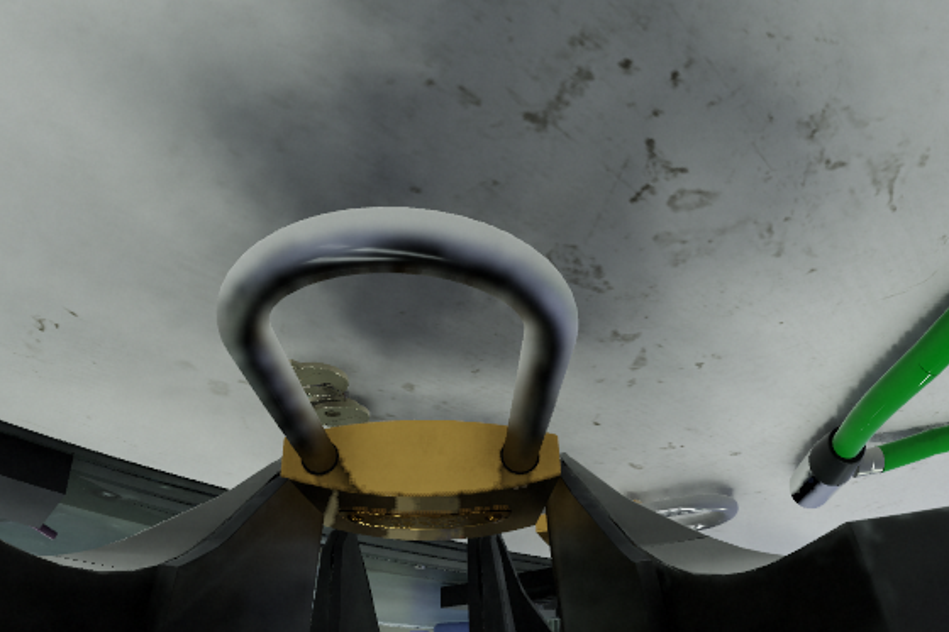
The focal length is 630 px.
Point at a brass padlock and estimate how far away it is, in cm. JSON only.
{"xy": [410, 471], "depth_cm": 12.5}
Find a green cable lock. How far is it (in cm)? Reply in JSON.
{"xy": [819, 475], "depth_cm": 23.4}
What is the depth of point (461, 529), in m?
0.151
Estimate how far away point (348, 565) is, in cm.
20.4
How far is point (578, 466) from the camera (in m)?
0.133
